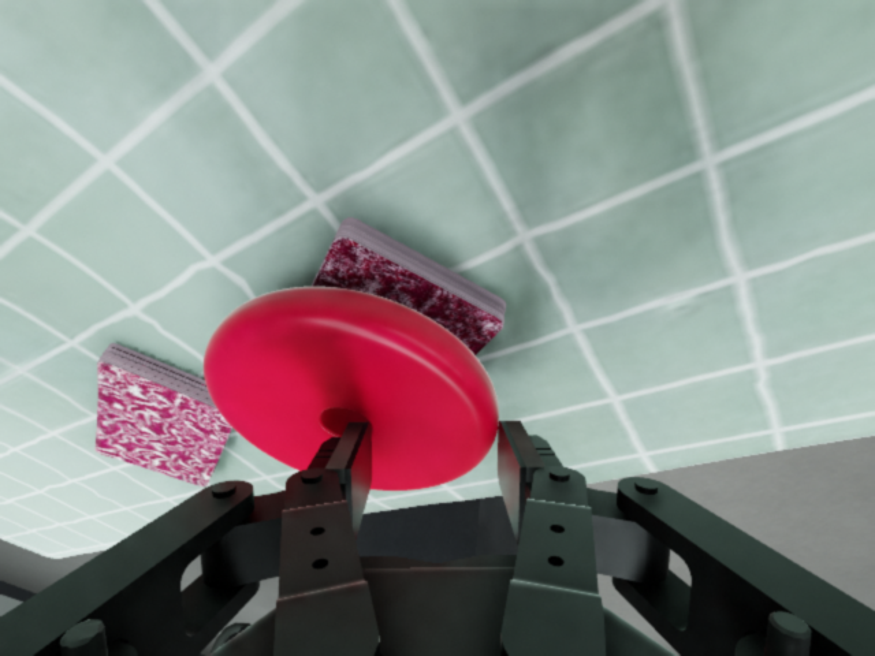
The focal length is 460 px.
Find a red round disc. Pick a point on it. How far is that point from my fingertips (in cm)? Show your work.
Where the fingertips would meet: at (435, 455), depth: about 15.1 cm
Red round disc: at (393, 381), depth: about 13.3 cm
Ahead = object depth - fingertip depth = 13.3 - 15.1 = -1.8 cm
Right of the fingertips: about -1.2 cm
Down from the fingertips: about -2.6 cm
Total distance = sqrt(ahead^2 + right^2 + down^2) = sqrt((-1.8)^2 + (-1.2)^2 + (-2.6)^2) = 3.4 cm
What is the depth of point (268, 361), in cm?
13.5
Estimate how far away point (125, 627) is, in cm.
7.4
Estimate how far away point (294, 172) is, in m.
0.13
